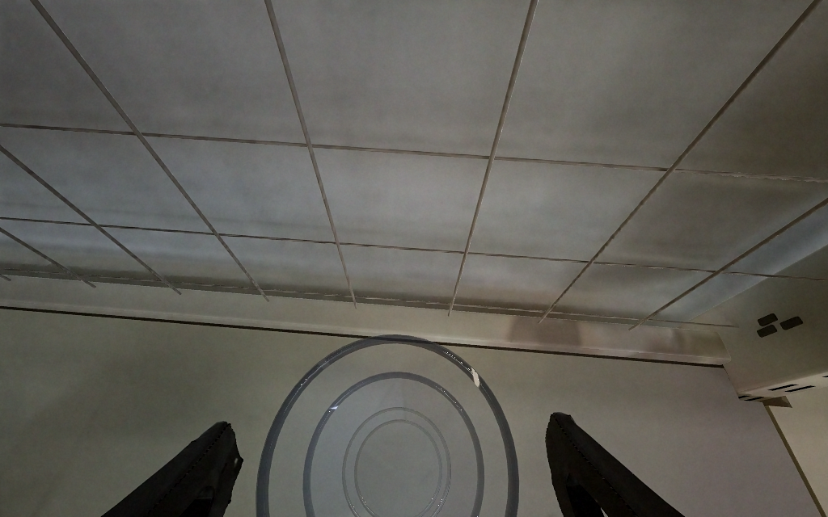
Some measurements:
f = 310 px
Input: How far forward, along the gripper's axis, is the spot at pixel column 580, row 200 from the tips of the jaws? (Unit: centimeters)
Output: 11.6 cm ahead.
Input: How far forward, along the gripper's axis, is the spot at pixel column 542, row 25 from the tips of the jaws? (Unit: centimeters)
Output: 8.0 cm ahead.
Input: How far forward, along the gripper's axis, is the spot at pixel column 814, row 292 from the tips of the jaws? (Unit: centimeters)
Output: 8.5 cm ahead.
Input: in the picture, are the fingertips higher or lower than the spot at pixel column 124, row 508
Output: In the picture, the fingertips appear higher than the spot at pixel column 124, row 508.
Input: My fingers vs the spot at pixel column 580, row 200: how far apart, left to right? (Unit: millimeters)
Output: For the spot at pixel column 580, row 200: 107 mm to the right.
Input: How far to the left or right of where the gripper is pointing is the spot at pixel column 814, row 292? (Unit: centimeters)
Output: 23.9 cm to the right.
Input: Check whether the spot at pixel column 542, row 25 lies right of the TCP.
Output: Yes.
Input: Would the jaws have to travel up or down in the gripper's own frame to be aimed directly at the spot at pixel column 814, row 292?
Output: In the gripper's own frame, pointing straight at the spot at pixel column 814, row 292 requires the gripper to move down.
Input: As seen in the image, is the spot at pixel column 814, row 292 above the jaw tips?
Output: Yes.
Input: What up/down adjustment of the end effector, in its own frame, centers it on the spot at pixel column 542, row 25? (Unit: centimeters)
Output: The up/down move of the end effector in its own frame that lines it up with the spot at pixel column 542, row 25 is 11.2 cm up.
